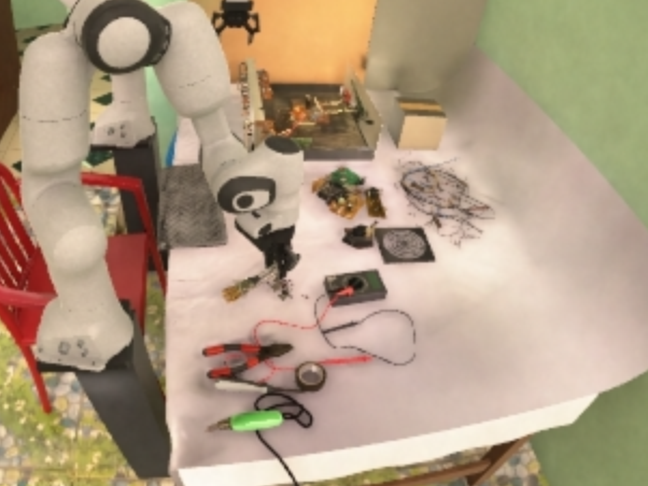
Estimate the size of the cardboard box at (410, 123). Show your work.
Physical size ≈ 18.2 cm
Opposite edges: (390, 122), (443, 126)
Apparent size = √((443 - 390)² + (126 - 122)²) = 53 px
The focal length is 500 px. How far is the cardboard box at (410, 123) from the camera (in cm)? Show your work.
Distance from the camera = focal length × physical size / apparent size = 500 × 18.2 / 53 = 171.7 cm
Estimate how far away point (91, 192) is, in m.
2.08
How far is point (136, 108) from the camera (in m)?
1.36
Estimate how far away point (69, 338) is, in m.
0.84
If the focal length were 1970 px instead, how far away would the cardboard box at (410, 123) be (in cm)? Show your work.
Distance from the camera = focal length × physical size / apparent size = 1970 × 18.2 / 53 = 676.5 cm
